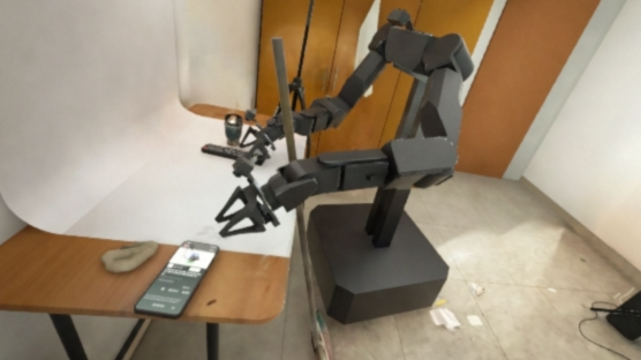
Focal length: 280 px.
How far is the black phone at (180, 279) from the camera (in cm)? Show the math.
Physical span ~ 16.1 cm
Endpoints: (153, 316), (209, 243)
Span in pixels = sqrt((209 - 153)**2 + (316 - 243)**2) = 92 px
Distance = focal length * physical span / span in pixels = 280 * 16.1 / 92 = 49.0 cm
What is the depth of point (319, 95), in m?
2.08
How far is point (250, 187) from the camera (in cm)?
54.3
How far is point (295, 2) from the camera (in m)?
1.77
